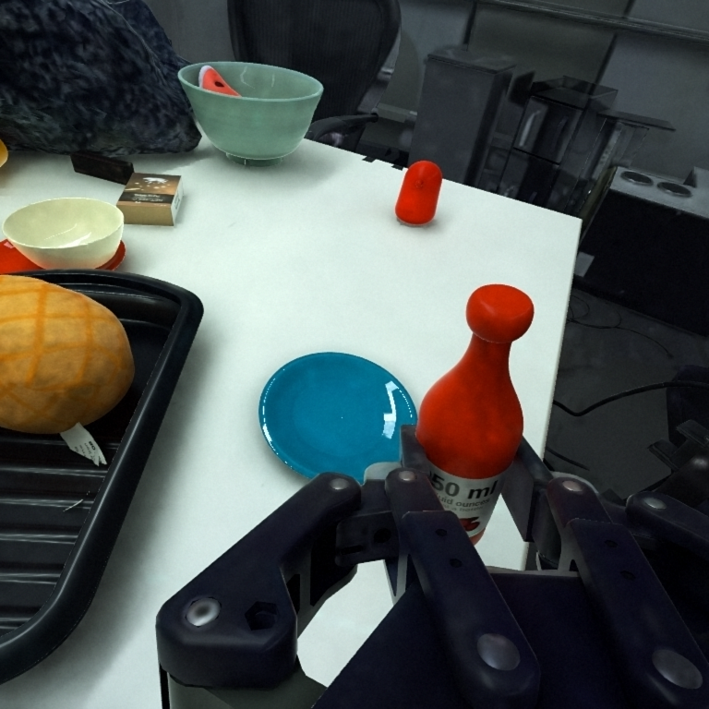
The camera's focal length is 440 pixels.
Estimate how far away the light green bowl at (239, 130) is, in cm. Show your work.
Real size ~ 13.5 cm
Opposite edges: (191, 104), (310, 124)
Size in the image = sqrt((310 - 191)**2 + (124 - 104)**2) = 121 px
Depth = focal length * real size / size in the image = 440 * 13.5 / 121 = 49.1 cm
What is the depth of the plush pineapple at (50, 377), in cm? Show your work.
Real size ~ 7.5 cm
Opposite edges: (33, 432), (77, 292)
Size in the image = sqrt((77 - 33)**2 + (432 - 292)**2) = 147 px
Depth = focal length * real size / size in the image = 440 * 7.5 / 147 = 22.4 cm
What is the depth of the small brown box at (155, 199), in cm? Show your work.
Real size ~ 5.8 cm
Opposite edges: (119, 197), (180, 201)
Size in the image = sqrt((180 - 119)**2 + (201 - 197)**2) = 61 px
Depth = focal length * real size / size in the image = 440 * 5.8 / 61 = 41.8 cm
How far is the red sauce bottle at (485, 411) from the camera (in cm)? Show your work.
Real size ~ 3.1 cm
Opposite edges: (428, 389), (523, 427)
Size in the image = sqrt((523 - 428)**2 + (427 - 389)**2) = 102 px
Depth = focal length * real size / size in the image = 440 * 3.1 / 102 = 13.4 cm
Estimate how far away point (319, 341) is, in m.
0.337
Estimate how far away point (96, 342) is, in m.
0.224
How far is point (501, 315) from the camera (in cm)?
11.0
